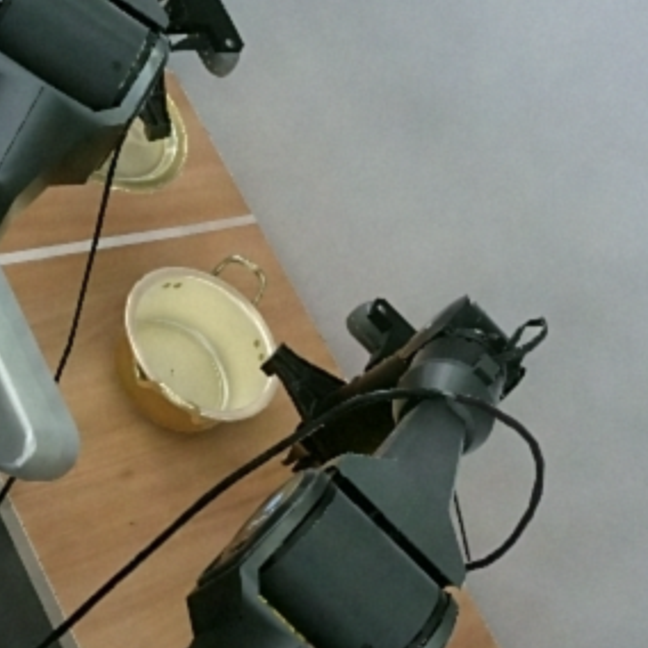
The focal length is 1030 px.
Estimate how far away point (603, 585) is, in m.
0.976
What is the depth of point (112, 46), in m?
0.519
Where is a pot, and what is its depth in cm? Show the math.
Location: (174, 357)
Edge pixels: (182, 267), (205, 428)
Apparent size = √((205 - 182)² + (428 - 267)²) = 163 px
Physical size ≈ 16.0 cm
Distance = focal length · physical size / apparent size = 1030 · 16.0 / 163 = 101.1 cm
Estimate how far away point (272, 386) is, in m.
0.987
